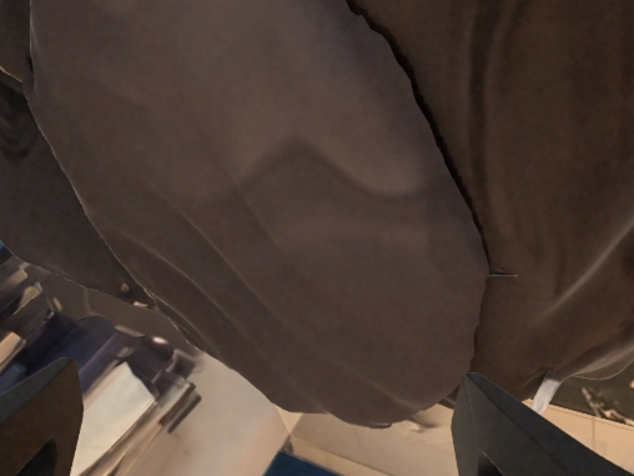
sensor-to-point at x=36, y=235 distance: 28 in
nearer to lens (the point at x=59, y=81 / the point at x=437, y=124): The point at x=437, y=124
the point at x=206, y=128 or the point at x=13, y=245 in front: The point at x=206, y=128
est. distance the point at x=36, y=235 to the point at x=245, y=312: 18 in
